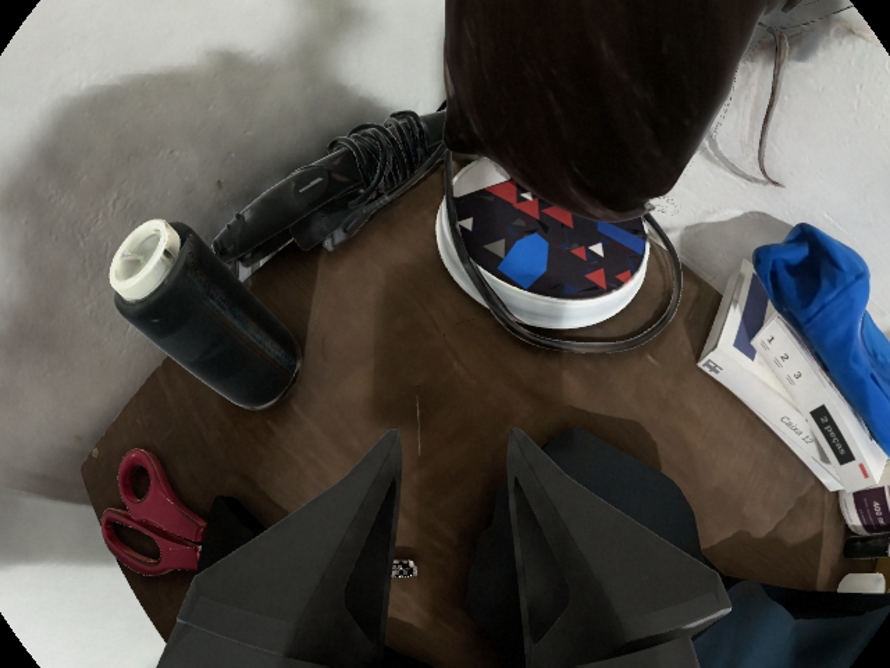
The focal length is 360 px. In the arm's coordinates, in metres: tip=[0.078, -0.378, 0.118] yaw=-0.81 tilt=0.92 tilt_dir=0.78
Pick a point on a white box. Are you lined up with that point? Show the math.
White box: at (819, 472)
Going straight down, the gripper lands at: (455, 465)
Gap right in the picture ≈ 0.266 m
Gap up in the picture ≈ -0.041 m
Picture right, in the arm's axes = (cos(yaw), sin(yaw)) = (cos(-0.81), sin(-0.81)) = (0.689, -0.724)
Picture up, in the arm's axes = (-sin(yaw), cos(yaw)) = (0.724, 0.689)
Move = gap right * picture right + gap up * picture up = 0.266 * (0.689, -0.724) + (-0.041) * (0.724, 0.689) = (0.154, -0.221) m
Goal = tip + move = (0.078, -0.378) + (0.154, -0.221) = (0.232, -0.599) m
Distance to move = sqrt(0.154^2 + (-0.221)^2) = 0.269 m
Lined up (within 0.02 m)? 0.269 >= 0.02, so no
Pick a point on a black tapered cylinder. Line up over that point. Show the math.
Black tapered cylinder: at (245, 369)
Going straight down, the gripper lands at: (455, 465)
Gap right in the picture ≈ -0.100 m
Gap up in the picture ≈ 0.034 m
Picture right, in the arm's axes = (cos(yaw), sin(yaw)) = (cos(-0.81), sin(-0.81)) = (0.689, -0.724)
Picture up, in the arm's axes = (-sin(yaw), cos(yaw)) = (0.724, 0.689)
Move = gap right * picture right + gap up * picture up = -0.100 * (0.689, -0.724) + 0.034 * (0.724, 0.689) = (-0.044, 0.096) m
Goal = tip + move = (0.078, -0.378) + (-0.044, 0.096) = (0.034, -0.282) m
Distance to move = sqrt((-0.044)^2 + 0.096^2) = 0.106 m
Lined up before moving (within 0.02 m)? 0.106 >= 0.02, so no
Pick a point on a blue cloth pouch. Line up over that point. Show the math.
Blue cloth pouch: at (835, 287)
Going straight down, the gripper lands at: (455, 465)
Gap right in the picture ≈ 0.192 m
Gap up in the picture ≈ 0.052 m
Picture right, in the arm's axes = (cos(yaw), sin(yaw)) = (cos(-0.81), sin(-0.81)) = (0.689, -0.724)
Picture up, in the arm's axes = (-sin(yaw), cos(yaw)) = (0.724, 0.689)
Move = gap right * picture right + gap up * picture up = 0.192 * (0.689, -0.724) + 0.052 * (0.724, 0.689) = (0.170, -0.103) m
Goal = tip + move = (0.078, -0.378) + (0.170, -0.103) = (0.248, -0.481) m
Distance to move = sqrt(0.170^2 + (-0.103)^2) = 0.199 m
Lined up before moving (within 0.02 m)? 0.199 >= 0.02, so no
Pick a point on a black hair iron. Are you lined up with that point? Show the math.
Black hair iron: at (306, 219)
Going straight down, the gripper lands at: (455, 465)
Gap right in the picture ≈ -0.101 m
Gap up in the picture ≈ 0.151 m
Picture right, in the arm's axes = (cos(yaw), sin(yaw)) = (cos(-0.81), sin(-0.81)) = (0.689, -0.724)
Picture up, in the arm's axes = (-sin(yaw), cos(yaw)) = (0.724, 0.689)
Move = gap right * picture right + gap up * picture up = -0.101 * (0.689, -0.724) + 0.151 * (0.724, 0.689) = (0.040, 0.177) m
Goal = tip + move = (0.078, -0.378) + (0.040, 0.177) = (0.118, -0.201) m
Distance to move = sqrt(0.040^2 + 0.177^2) = 0.181 m
Lined up (within 0.02 m)? 0.181 >= 0.02, so no
